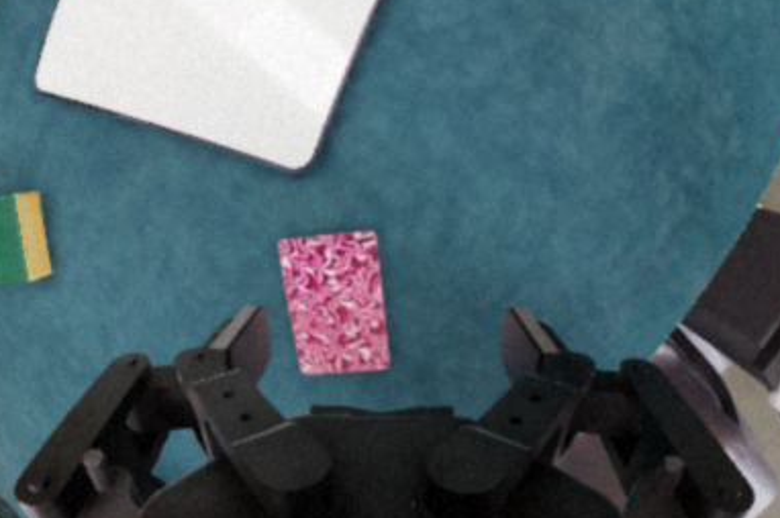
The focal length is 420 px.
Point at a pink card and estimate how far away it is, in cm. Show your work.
Location: (337, 286)
Opposite edges: (288, 309), (383, 298)
Size in the image = √((383 - 288)² + (309 - 298)²) = 96 px
Physical size ≈ 5.8 cm
Depth = focal length × physical size / size in the image = 420 × 5.8 / 96 = 25.4 cm
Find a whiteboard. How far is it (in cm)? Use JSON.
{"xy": [256, 41], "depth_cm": 19.3}
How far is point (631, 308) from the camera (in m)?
0.25
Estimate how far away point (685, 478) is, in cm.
6.0
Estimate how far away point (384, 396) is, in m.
0.26
